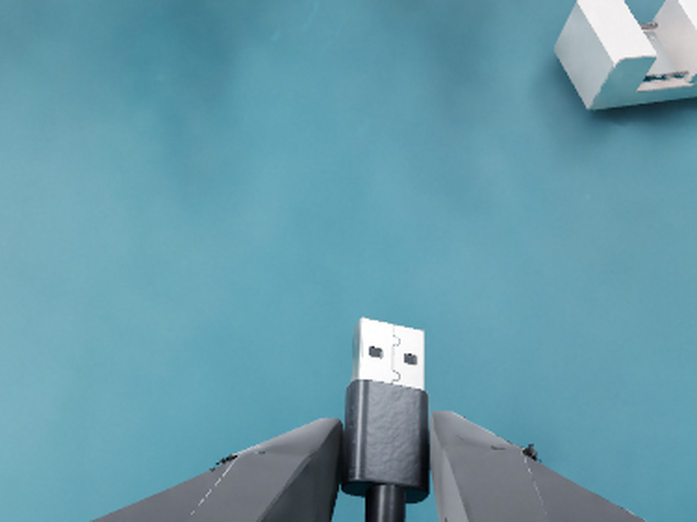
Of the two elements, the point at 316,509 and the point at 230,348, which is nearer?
the point at 316,509

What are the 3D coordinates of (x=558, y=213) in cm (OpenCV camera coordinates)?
(5.7, -1.3, 26.7)

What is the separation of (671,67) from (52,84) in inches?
6.92

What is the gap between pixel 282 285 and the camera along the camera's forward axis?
9.28 inches

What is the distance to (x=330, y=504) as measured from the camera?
159 millimetres

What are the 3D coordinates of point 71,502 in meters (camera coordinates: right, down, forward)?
(-0.053, 0.047, 0.199)

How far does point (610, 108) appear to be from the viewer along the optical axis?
294mm

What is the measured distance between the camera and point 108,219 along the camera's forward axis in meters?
0.236

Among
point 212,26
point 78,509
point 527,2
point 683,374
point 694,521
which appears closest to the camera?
point 78,509

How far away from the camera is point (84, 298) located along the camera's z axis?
0.223 metres

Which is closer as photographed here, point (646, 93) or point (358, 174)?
point (358, 174)

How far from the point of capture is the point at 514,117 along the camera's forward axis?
0.283 m

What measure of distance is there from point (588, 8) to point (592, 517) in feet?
0.668

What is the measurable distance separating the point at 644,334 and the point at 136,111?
139 mm

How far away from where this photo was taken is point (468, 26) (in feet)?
0.984

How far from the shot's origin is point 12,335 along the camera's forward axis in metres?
0.215

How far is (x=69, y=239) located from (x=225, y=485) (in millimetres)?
119
